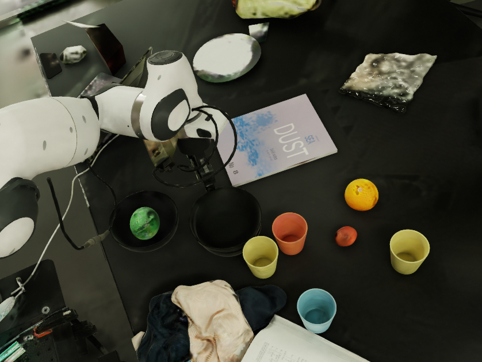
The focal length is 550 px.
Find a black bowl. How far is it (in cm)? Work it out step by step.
Location: (226, 206)
Opposite edges: (188, 219), (261, 219)
Size in the image = 261 - 188 = 73 px
Actual size ≈ 16.9 cm
Depth = focal length * actual size / size in the image = 550 * 16.9 / 73 = 127.3 cm
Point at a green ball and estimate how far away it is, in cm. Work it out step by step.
Location: (147, 228)
Opposite edges: (144, 207), (144, 239)
Size in the image = 239 - 207 = 32 px
Actual size ≈ 7.9 cm
Depth = focal length * actual size / size in the image = 550 * 7.9 / 32 = 135.8 cm
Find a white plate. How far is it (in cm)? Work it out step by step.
Location: (218, 65)
Opposite edges: (193, 68), (260, 46)
Size in the image = sqrt((260 - 193)^2 + (68 - 46)^2) = 71 px
Actual size ≈ 21.0 cm
Depth = focal length * actual size / size in the image = 550 * 21.0 / 71 = 162.7 cm
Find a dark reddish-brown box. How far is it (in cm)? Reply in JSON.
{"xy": [113, 50], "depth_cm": 166.9}
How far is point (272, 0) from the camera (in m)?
1.645
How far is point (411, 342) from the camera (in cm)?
111.0
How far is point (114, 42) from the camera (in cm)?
169.2
